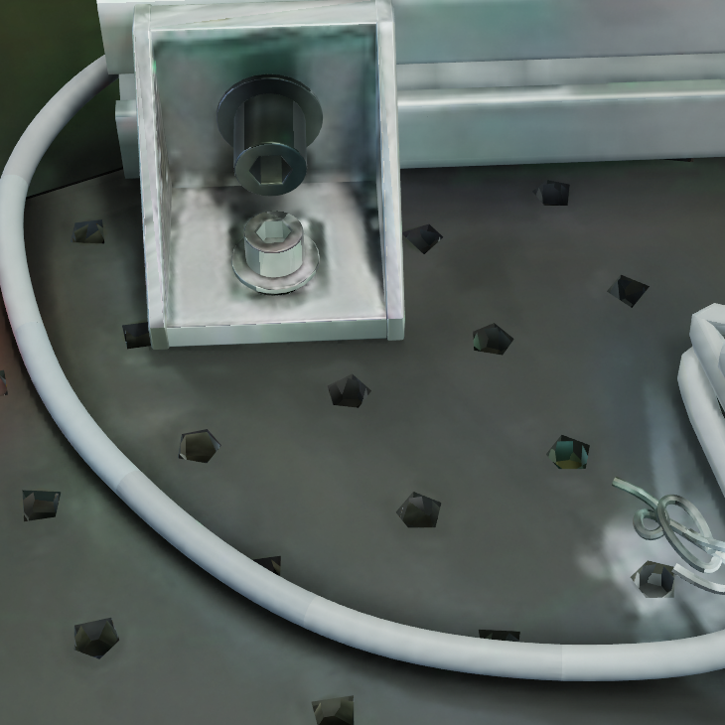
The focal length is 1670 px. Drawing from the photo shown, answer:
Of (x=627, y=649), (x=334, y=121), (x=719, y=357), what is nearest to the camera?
(x=627, y=649)

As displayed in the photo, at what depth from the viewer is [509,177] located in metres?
0.294

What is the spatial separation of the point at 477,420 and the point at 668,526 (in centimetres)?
4.2

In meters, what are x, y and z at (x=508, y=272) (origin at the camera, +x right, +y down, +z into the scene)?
(0.024, -0.015, 0.279)

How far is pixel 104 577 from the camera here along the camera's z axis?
24.0 cm

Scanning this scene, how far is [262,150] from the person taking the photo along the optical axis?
0.859 ft

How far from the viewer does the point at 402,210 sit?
0.947ft

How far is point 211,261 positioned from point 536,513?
69 millimetres

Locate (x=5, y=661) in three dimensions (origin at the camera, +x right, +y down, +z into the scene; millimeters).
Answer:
(-50, 42, 231)

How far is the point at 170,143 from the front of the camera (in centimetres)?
27.7

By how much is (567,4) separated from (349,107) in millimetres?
39

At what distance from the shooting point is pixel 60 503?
249 mm

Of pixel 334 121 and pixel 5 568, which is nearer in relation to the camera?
pixel 5 568

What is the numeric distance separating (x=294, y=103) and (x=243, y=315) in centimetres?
3.5

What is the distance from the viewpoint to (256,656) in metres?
0.231

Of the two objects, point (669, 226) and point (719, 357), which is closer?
point (719, 357)

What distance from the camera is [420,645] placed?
225 mm
